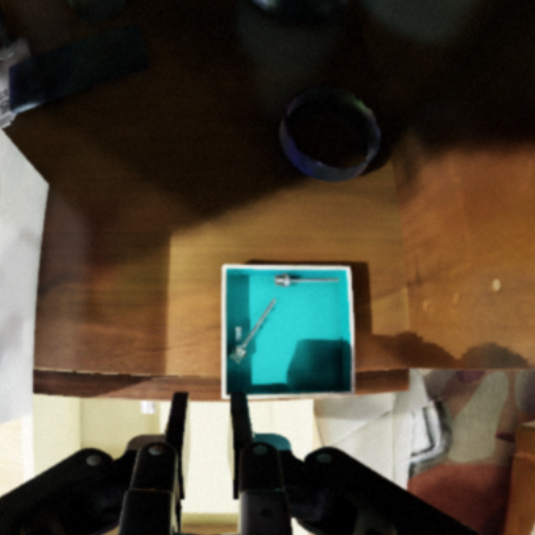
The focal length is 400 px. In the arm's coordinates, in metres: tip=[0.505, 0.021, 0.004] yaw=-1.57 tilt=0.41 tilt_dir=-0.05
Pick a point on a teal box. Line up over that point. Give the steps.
Teal box: at (305, 332)
Going straight down, the gripper lands at: (209, 393)
Gap right in the image ~ 0.055 m
Gap up in the image ~ 0.035 m
Image right, in the arm's axes = (cos(yaw), sin(yaw)) = (cos(-1.57), sin(-1.57)) = (0.001, -1.000)
Image up, in the arm's axes = (-sin(yaw), cos(yaw)) = (1.000, 0.001)
Move = gap right * image right + gap up * image up = 0.055 * (0.001, -1.000) + 0.035 * (1.000, 0.001) = (0.035, -0.055) m
Goal = tip + move = (0.505, 0.021) + (0.035, -0.055) = (0.540, -0.034) m
Length of the move = sqrt(0.035**2 + (-0.055)**2) = 0.065 m
Lined up before moving (within 0.02 m)? 0.065 >= 0.02, so no
